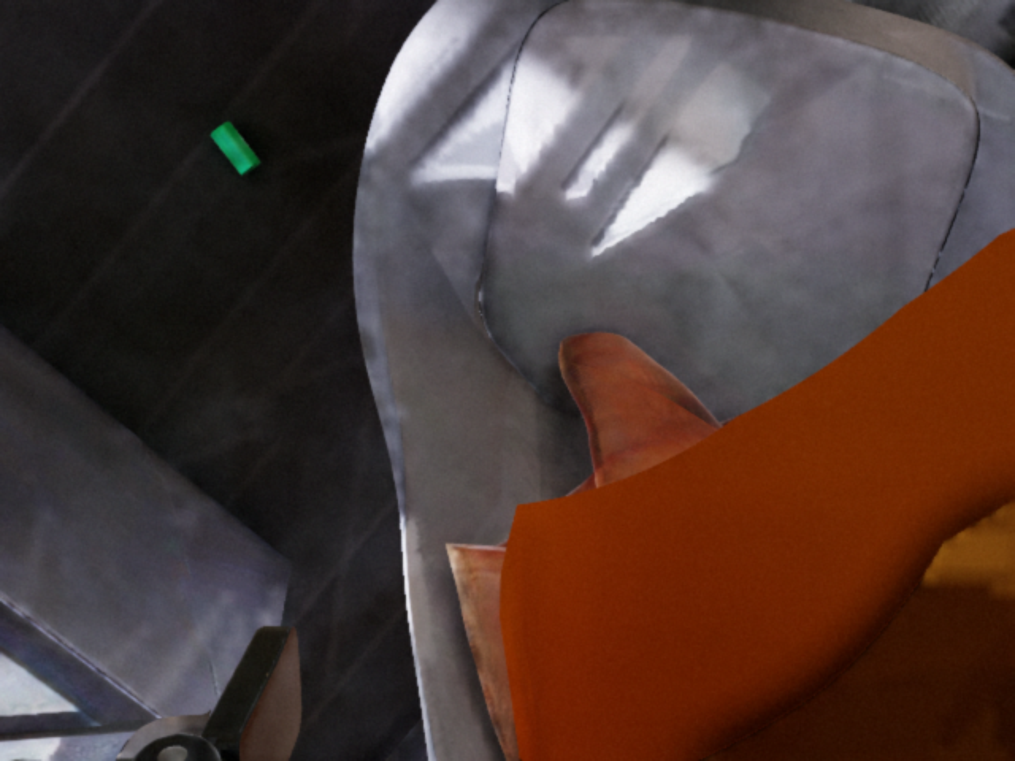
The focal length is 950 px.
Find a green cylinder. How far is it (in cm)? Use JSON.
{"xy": [243, 154], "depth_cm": 114.8}
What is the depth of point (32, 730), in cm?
63.5
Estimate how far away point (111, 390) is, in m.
1.192
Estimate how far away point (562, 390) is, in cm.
92.6
